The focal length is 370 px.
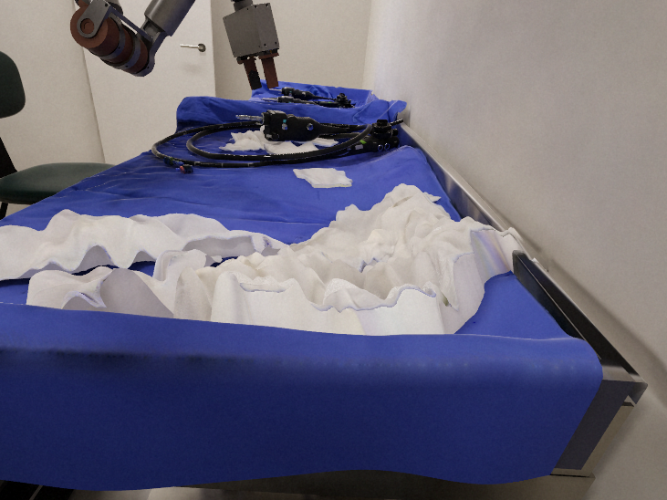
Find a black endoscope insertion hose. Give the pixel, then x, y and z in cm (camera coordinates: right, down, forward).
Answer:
(237, 166), at (-19.3, -16.9, 74.8)

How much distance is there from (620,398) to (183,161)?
747mm

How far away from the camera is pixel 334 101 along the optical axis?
5.892ft

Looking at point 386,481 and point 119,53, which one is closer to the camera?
point 386,481

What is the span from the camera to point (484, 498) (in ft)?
0.818

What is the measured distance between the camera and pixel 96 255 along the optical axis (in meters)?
0.380

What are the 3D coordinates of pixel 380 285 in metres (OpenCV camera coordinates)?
(0.040, 0.030, 0.313)

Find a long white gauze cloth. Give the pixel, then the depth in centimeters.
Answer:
(104, 242), 38.2 centimeters

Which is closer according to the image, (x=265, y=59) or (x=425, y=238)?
(x=425, y=238)

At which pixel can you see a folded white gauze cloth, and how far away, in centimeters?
(327, 176), 73.5 centimeters

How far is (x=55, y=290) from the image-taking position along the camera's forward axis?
25.5cm

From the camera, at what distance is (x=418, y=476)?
0.239 meters

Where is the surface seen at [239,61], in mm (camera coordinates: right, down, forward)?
(-220, -443, 869)

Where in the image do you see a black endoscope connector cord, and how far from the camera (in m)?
(286, 157), 0.767 m

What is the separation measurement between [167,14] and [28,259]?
568 millimetres

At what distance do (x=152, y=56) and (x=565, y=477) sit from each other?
0.889 metres

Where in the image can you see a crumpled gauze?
[430, 258]

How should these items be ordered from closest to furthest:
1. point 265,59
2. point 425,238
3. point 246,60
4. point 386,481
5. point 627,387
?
point 627,387 → point 386,481 → point 425,238 → point 265,59 → point 246,60

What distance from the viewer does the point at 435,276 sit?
1.044 feet

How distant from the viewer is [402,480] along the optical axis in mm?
241

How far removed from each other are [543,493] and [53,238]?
1.601 feet

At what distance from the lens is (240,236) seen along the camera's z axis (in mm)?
407
